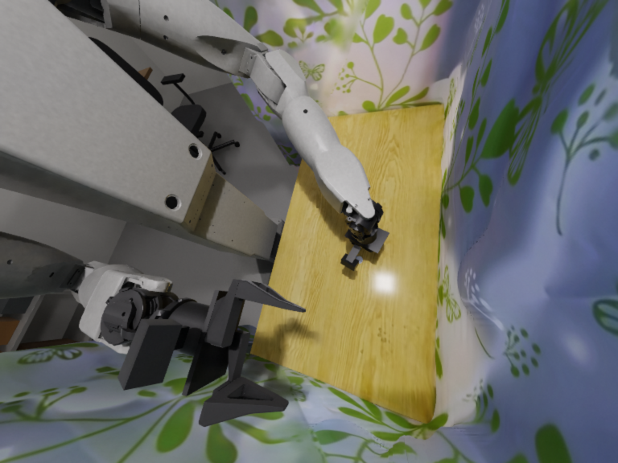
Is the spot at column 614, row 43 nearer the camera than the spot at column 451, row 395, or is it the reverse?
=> spot at column 614, row 43
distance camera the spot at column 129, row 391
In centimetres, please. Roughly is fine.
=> 34
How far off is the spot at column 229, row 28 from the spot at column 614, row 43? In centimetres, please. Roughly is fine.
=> 56
